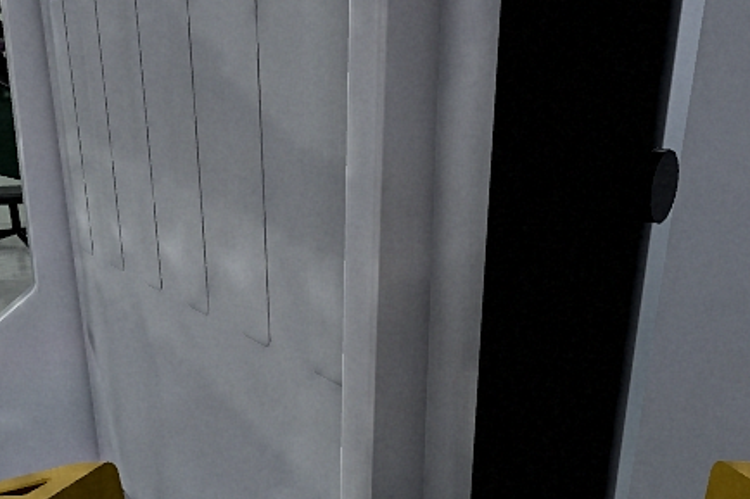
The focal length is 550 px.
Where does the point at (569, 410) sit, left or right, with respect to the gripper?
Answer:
right
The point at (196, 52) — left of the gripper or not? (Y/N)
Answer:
Y
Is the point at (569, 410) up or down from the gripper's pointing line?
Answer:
down
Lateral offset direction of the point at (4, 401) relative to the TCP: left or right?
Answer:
left
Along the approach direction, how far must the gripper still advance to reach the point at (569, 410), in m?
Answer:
0.039 metres
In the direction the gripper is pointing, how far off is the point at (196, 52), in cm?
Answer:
15.6 centimetres
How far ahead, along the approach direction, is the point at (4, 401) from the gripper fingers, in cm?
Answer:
22.2 centimetres
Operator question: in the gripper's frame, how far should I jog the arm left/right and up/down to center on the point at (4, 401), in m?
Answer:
left 0.260 metres, down 0.144 metres
